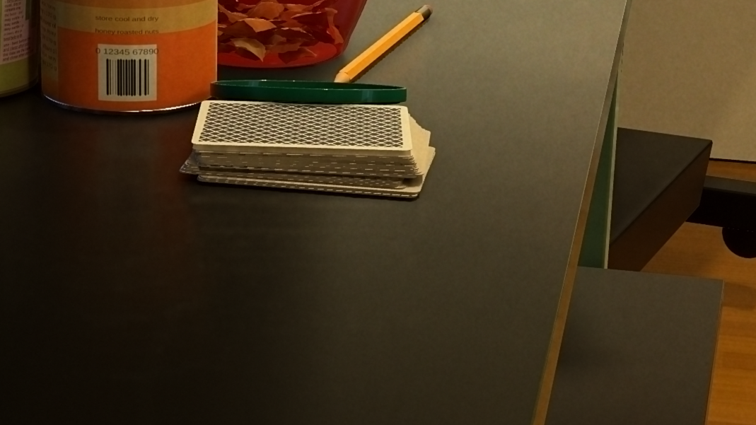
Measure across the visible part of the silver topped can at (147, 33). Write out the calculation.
Physical span ≈ 8.0 cm
Edge pixels: (41, 33), (217, 33)
Span in pixels = 217 − 41 = 176 px
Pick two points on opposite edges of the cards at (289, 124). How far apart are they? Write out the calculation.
Physical span ≈ 9.0 cm
Edge pixels: (196, 122), (410, 128)
Span in pixels = √((410 − 196)² + (128 − 122)²) = 214 px
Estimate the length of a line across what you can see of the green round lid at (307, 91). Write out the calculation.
Physical span ≈ 8.9 cm
Edge pixels: (210, 89), (406, 95)
Span in pixels = √((406 − 210)² + (95 − 89)²) = 196 px
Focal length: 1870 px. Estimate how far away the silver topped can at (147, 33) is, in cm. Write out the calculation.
Distance from the camera = focal length × physical span / span in pixels = 1870 × 8.0 / 176 = 85.0 cm
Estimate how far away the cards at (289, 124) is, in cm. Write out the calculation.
Distance from the camera = focal length × physical span / span in pixels = 1870 × 9.0 / 214 = 78.6 cm
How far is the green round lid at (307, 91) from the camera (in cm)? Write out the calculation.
Distance from the camera = focal length × physical span / span in pixels = 1870 × 8.9 / 196 = 84.9 cm
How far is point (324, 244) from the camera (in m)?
0.699
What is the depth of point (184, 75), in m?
0.859
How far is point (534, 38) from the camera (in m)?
1.036
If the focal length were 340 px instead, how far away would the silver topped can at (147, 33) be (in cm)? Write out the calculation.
Distance from the camera = focal length × physical span / span in pixels = 340 × 8.0 / 176 = 15.5 cm
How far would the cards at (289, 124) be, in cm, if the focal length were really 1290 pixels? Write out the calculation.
Distance from the camera = focal length × physical span / span in pixels = 1290 × 9.0 / 214 = 54.3 cm
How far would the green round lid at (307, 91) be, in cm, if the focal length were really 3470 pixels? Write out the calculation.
Distance from the camera = focal length × physical span / span in pixels = 3470 × 8.9 / 196 = 157.6 cm
